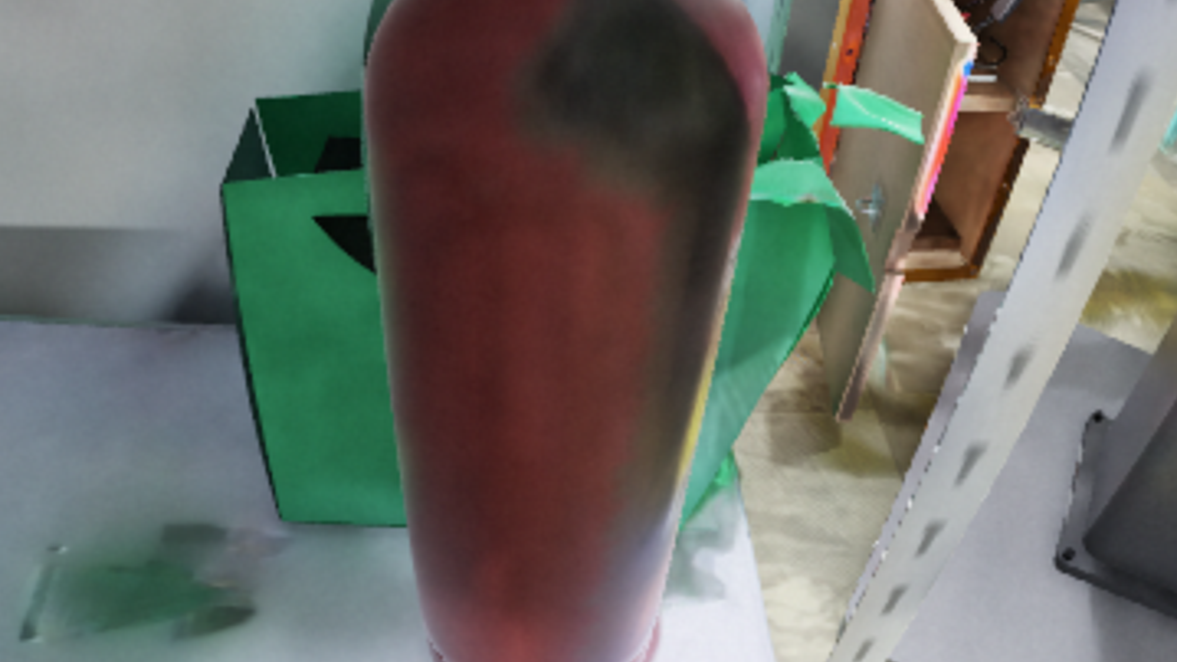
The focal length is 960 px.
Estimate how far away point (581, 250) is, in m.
0.32
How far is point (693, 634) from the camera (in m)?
0.62
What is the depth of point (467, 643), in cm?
50.5
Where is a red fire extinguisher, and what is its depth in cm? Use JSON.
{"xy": [611, 139], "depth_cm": 30.3}
